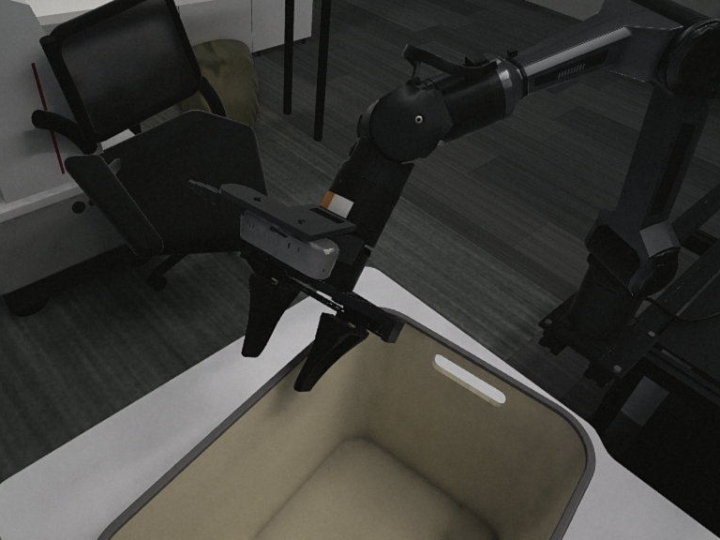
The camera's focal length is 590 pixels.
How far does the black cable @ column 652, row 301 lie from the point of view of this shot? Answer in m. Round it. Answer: Approx. 0.9 m.
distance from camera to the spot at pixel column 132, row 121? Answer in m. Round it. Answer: Approx. 1.5 m.
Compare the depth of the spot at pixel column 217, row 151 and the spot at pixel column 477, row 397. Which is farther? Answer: The spot at pixel column 217, row 151.
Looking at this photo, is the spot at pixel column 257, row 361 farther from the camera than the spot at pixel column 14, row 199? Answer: No.
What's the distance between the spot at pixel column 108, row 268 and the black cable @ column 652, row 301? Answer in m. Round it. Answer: Approx. 1.5 m.
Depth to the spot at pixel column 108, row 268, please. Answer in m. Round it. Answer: Approx. 1.8 m.
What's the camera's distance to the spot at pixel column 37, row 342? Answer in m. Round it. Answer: Approx. 1.7 m.
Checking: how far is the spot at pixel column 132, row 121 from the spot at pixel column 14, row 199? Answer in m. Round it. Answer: Approx. 0.4 m.
